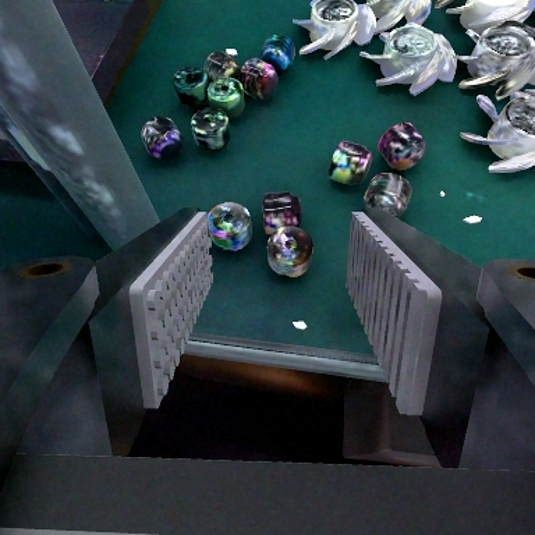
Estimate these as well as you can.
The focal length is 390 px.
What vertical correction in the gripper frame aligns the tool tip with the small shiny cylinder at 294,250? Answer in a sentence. The up/down move of the end effector in its own frame that lines it up with the small shiny cylinder at 294,250 is 1.5cm down.
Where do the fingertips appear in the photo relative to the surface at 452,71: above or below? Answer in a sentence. In the photo, the fingertips are below the surface at 452,71.
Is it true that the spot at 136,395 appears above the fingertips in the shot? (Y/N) N.
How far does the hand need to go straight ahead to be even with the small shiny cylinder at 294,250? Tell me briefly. 4.7cm ahead.
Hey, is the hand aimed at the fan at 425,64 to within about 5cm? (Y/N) N
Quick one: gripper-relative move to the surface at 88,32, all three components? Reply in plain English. To get to the surface at 88,32: 9.8cm to the left, 7.7cm up and 11.7cm forward.
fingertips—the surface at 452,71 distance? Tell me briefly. Estimated at 18.5cm.
